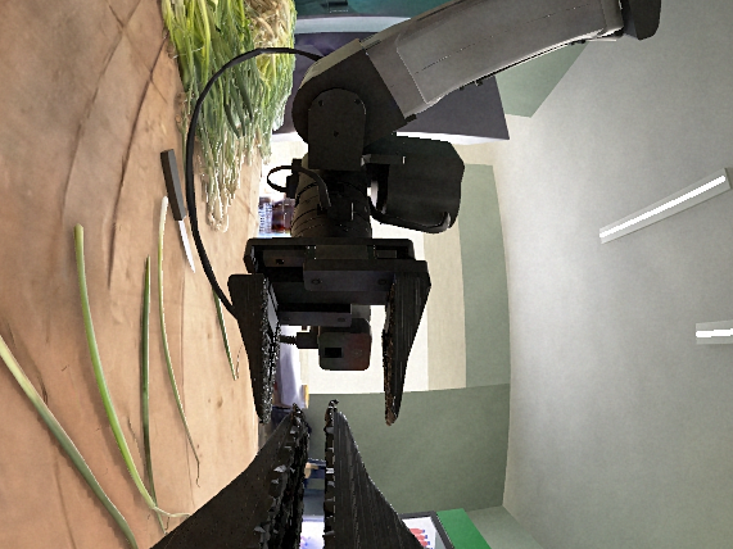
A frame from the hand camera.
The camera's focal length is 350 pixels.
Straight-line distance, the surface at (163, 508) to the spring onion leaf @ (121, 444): 13.6cm.
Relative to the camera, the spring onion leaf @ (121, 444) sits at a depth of 23.4cm.
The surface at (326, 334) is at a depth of 26.0cm.
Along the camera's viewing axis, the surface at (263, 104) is 72.7cm out.
